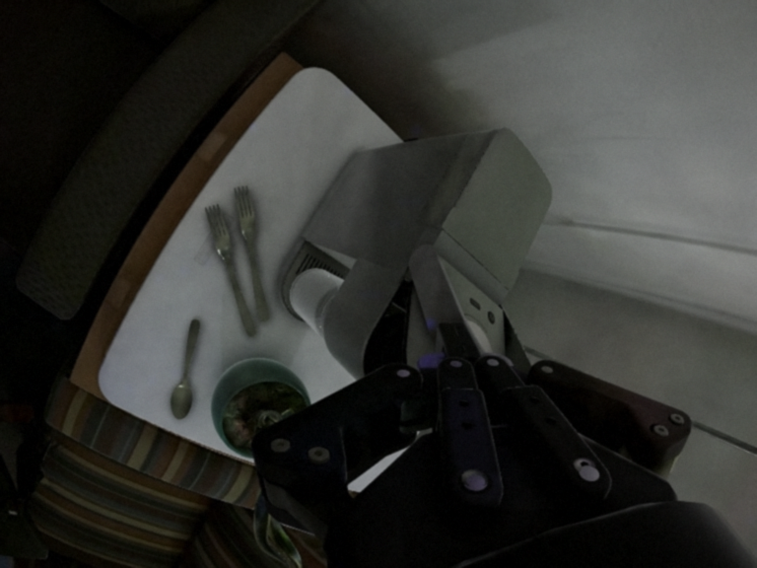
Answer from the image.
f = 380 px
Seen from the gripper's frame, the fingertips reach the silver fork at pixel 249,227 by moving 8.2 inches to the left, 0.3 inches up and 13.0 inches forward.
For a straight-on approach to point 465,234, shift the end effector 1.6 inches to the right and 0.9 inches up.
In this image, point 285,323 sits on the gripper's left.
Taken left-right from the claw, point 356,238 is located 2.3 inches to the left.
Only counting the approach direction, point 285,323 is forward of the fingertip plane by 14.3 inches.
